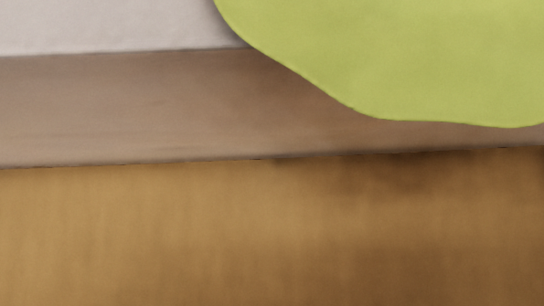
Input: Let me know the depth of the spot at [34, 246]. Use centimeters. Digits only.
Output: 19.7
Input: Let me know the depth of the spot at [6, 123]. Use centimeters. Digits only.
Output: 15.2
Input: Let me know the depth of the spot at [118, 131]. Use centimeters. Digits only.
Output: 16.4
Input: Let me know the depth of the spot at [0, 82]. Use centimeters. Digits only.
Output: 12.3
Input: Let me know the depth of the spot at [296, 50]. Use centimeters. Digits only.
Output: 9.9
